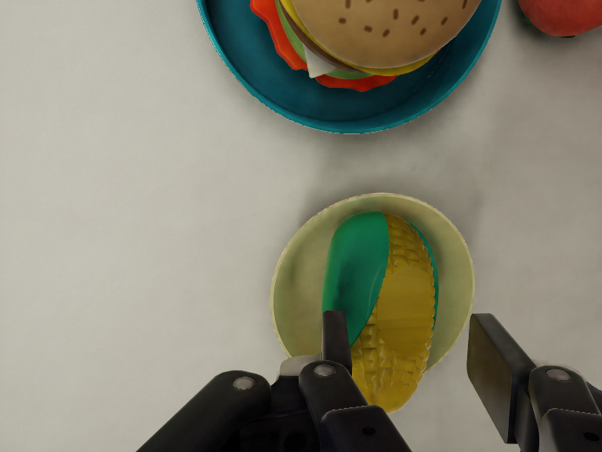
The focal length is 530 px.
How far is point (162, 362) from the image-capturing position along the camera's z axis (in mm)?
233

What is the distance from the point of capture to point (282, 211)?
22.7 cm

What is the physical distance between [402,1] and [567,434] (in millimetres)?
118

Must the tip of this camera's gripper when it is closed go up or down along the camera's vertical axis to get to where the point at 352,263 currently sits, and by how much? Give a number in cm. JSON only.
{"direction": "up", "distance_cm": 2.2}

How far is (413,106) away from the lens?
0.689 ft

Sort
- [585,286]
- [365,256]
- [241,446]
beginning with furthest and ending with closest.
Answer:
1. [585,286]
2. [365,256]
3. [241,446]

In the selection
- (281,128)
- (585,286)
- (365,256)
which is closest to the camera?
(365,256)

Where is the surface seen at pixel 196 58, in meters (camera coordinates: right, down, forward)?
(-0.041, -0.066, 0.207)

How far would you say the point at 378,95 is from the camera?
22.0 centimetres

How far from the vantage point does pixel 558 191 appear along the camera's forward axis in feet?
0.812

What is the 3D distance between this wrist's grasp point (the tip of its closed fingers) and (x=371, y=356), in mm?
23

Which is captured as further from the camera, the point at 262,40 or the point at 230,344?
the point at 230,344

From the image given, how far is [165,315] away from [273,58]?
0.384ft

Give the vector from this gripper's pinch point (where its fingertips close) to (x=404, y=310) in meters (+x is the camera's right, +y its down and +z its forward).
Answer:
(0.005, -0.005, 0.025)

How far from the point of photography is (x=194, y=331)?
232 mm

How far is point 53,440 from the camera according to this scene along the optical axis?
23.2cm

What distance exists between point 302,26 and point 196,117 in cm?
6.6

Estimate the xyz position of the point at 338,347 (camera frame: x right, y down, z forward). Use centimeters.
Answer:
(1.0, 3.2, 14.0)

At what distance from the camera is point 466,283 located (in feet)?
0.694

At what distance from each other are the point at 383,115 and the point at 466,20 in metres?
0.058

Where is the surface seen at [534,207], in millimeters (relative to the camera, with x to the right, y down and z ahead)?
(110, -9, 247)

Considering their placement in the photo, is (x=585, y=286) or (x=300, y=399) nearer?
(x=300, y=399)

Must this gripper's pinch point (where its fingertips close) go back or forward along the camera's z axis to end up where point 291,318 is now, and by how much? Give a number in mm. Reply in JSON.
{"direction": "forward", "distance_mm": 48}

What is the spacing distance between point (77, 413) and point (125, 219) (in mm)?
90

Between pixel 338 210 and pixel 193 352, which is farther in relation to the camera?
pixel 193 352

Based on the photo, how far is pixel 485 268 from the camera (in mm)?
250

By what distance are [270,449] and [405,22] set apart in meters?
0.121
